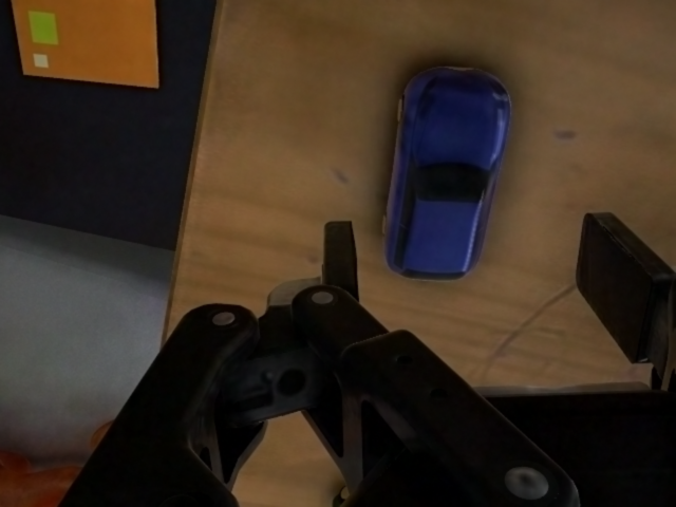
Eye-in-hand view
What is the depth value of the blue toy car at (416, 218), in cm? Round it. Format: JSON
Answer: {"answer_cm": 20}
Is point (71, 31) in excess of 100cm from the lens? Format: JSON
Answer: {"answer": false}
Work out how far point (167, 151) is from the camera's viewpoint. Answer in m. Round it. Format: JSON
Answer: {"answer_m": 0.79}
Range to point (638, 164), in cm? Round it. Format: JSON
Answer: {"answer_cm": 21}
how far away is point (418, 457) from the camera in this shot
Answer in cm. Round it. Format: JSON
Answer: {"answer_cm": 8}
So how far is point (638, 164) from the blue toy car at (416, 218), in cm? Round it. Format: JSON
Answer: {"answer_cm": 8}
